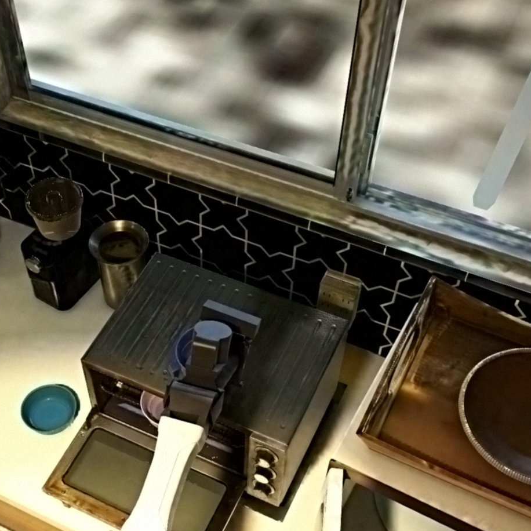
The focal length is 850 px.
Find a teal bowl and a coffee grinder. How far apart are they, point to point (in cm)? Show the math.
Teal bowl: pixel (51, 412), depth ≈ 179.5 cm
Coffee grinder: pixel (57, 264), depth ≈ 182.7 cm
Difference across the image ≈ 31.7 cm
Depth difference = 182.7 − 179.5 = 3.2 cm
Total distance = √(difference across the image² + depth difference²) = √(31.7² + 3.2²) = 31.9 cm
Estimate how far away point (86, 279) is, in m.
1.95
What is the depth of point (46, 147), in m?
1.85
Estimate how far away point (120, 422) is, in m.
1.70
